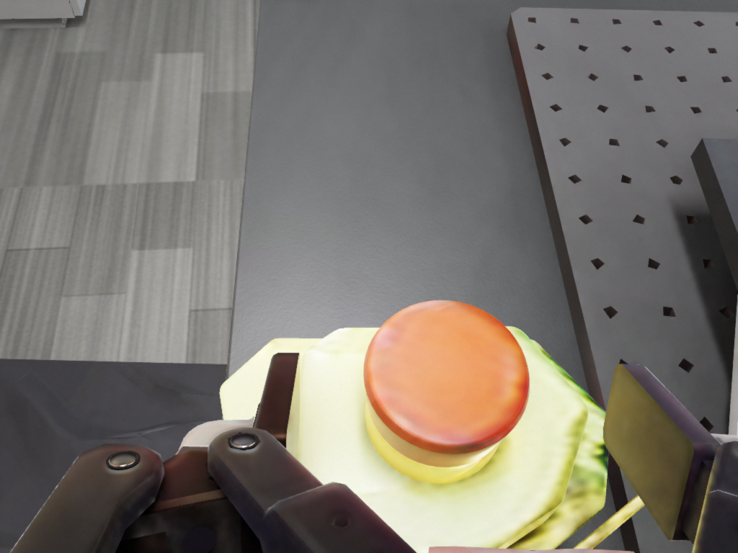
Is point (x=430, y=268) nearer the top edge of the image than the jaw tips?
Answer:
Yes.
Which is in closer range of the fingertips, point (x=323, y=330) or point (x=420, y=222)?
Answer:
From the fingertips, the nearer of point (x=323, y=330) and point (x=420, y=222) is point (x=323, y=330).
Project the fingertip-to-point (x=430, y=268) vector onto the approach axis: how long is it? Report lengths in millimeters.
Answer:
Along the gripper's pointing direction, point (x=430, y=268) lies ahead of the fingertips by 146 millimeters.
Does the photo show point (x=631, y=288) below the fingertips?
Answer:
No.
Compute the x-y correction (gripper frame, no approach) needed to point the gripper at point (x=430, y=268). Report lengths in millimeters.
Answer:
The alignment correction needed for point (x=430, y=268) in the gripper frame is 12 millimeters to the right and 17 millimeters down.
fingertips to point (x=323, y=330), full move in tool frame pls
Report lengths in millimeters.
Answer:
The fingertips will meet point (x=323, y=330) after a gripper-frame move of 37 millimeters to the left, 36 millimeters down and 119 millimeters forward.
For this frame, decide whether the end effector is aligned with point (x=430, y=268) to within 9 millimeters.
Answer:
no
